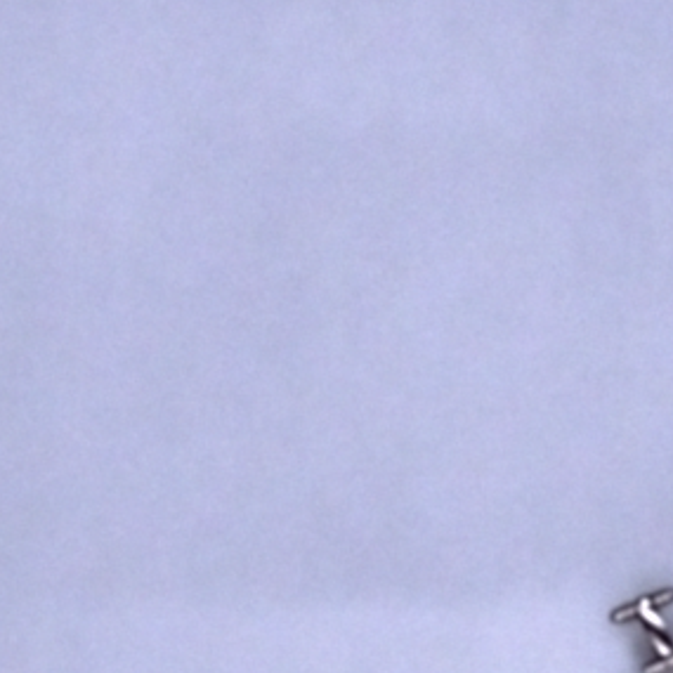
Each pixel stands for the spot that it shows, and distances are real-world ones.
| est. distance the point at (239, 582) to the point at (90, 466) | 4.7 centimeters |
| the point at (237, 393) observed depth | 21.9 centimeters |
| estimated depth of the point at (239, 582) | 20.8 centimeters |
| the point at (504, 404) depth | 21.0 centimeters |
